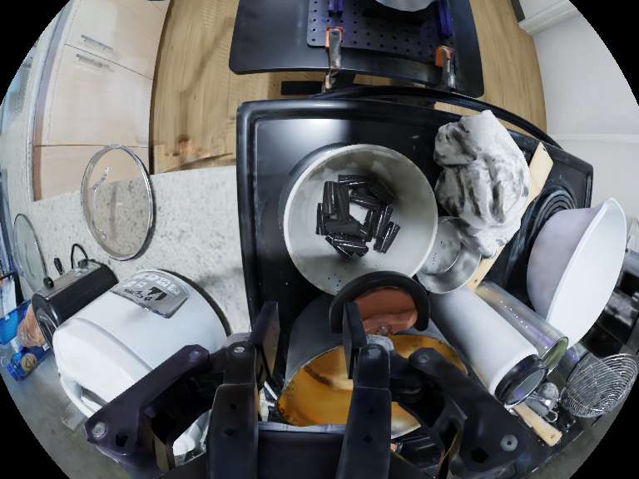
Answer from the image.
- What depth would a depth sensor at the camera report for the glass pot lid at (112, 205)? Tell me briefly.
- It's 312 mm away.
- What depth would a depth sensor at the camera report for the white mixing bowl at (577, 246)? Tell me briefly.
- It's 184 mm away.
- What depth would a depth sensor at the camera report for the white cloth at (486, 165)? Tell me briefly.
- It's 236 mm away.
